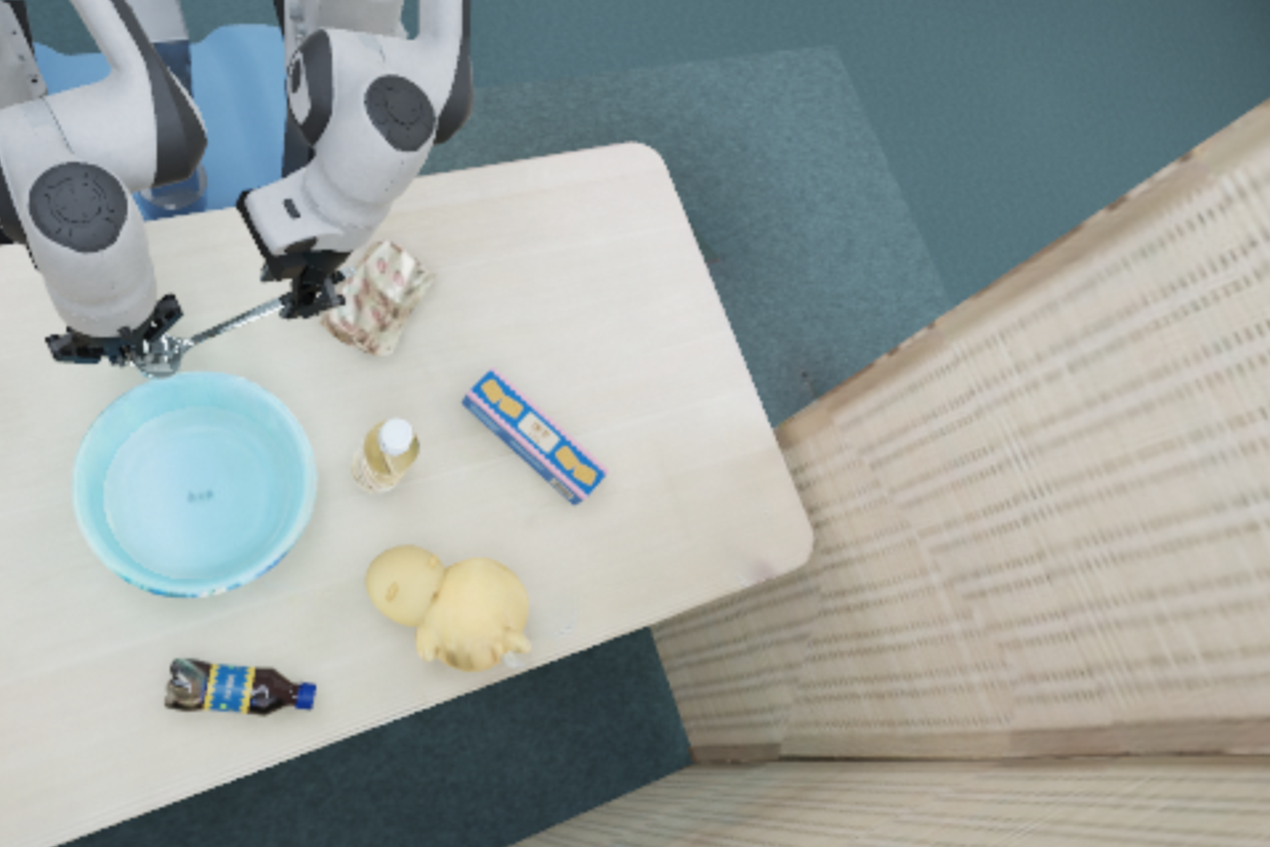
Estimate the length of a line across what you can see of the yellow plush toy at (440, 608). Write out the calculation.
Real size: about 19.0 cm
Edge pixels: (369, 596), (525, 623)
Size in the image = sqrt((525 - 369)^2 + (623 - 596)^2) = 158 px
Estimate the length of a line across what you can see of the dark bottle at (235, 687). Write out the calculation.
Real size: about 14.0 cm
Edge pixels: (167, 683), (297, 692)
Size in the image = sqrt((297 - 167)^2 + (692 - 683)^2) = 130 px
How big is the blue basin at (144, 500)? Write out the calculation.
Real size: about 26.3 cm
Edge pixels: (193, 371), (193, 597)
Size in the image = 597 - 371 = 226 px
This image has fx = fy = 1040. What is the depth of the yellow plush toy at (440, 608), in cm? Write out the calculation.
Depth = focal length * real size / size in the image = 1040 * 19.0 / 158 = 125.1 cm
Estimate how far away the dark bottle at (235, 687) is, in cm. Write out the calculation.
Depth = focal length * real size / size in the image = 1040 * 14.0 / 130 = 112.0 cm
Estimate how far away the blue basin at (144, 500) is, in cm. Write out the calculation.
Depth = focal length * real size / size in the image = 1040 * 26.3 / 226 = 121.0 cm
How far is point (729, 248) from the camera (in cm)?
256.9
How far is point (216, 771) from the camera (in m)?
1.18
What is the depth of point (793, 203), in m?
2.68
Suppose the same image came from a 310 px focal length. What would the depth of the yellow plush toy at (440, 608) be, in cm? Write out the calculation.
Depth = focal length * real size / size in the image = 310 * 19.0 / 158 = 37.3 cm
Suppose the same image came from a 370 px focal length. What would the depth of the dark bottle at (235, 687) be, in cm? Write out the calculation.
Depth = focal length * real size / size in the image = 370 * 14.0 / 130 = 39.8 cm
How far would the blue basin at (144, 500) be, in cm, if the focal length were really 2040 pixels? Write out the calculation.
Depth = focal length * real size / size in the image = 2040 * 26.3 / 226 = 237.4 cm
